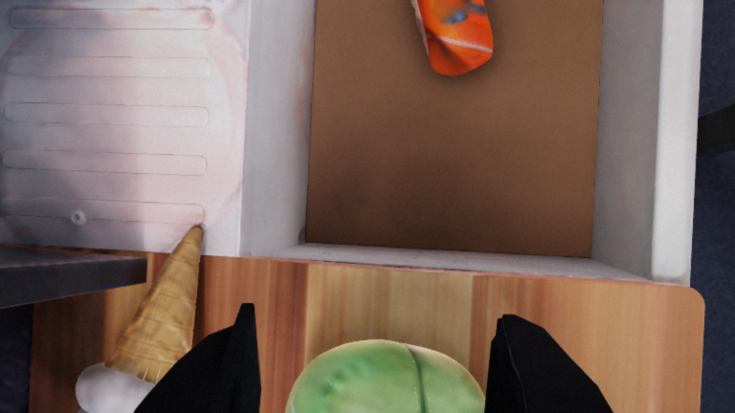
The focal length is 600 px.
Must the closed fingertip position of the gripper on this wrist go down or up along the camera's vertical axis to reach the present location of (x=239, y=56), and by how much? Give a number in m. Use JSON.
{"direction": "up", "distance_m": 0.092}

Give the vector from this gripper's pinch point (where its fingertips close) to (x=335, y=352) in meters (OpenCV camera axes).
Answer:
(-0.011, 0.007, 0.043)

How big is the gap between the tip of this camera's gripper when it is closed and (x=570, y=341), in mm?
97

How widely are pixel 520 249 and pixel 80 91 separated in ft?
0.696

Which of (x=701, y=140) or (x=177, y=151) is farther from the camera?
(x=701, y=140)

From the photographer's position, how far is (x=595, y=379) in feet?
0.673

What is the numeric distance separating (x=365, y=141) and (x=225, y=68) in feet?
0.355

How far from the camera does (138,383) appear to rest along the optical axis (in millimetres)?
190

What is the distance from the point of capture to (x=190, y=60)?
225 millimetres

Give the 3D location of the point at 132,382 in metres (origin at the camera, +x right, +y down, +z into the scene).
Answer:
(-0.074, 0.055, 0.190)

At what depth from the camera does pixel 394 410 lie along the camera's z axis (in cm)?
15.5

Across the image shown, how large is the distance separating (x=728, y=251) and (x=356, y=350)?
0.664m

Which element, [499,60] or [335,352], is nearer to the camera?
[335,352]

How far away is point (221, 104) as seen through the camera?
0.224 metres

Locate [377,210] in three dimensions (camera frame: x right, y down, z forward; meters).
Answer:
(0.005, 0.002, 0.317)

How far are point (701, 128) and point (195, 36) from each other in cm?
55.6

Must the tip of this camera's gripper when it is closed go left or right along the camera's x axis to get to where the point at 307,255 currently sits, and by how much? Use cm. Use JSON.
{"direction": "left", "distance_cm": 2.6}

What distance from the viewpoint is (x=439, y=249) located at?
31.2 cm

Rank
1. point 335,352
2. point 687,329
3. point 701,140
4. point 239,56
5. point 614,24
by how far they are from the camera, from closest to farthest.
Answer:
point 335,352, point 687,329, point 239,56, point 614,24, point 701,140

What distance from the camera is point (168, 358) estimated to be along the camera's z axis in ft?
0.660

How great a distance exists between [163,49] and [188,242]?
7.4 centimetres

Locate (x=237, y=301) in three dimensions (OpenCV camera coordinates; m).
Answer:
(-0.048, 0.035, 0.223)

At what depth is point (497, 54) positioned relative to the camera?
1.013 feet

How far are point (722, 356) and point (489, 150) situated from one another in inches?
21.79

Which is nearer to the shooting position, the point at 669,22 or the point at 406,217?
the point at 669,22

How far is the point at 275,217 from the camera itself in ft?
0.874

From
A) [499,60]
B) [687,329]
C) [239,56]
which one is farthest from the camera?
[499,60]
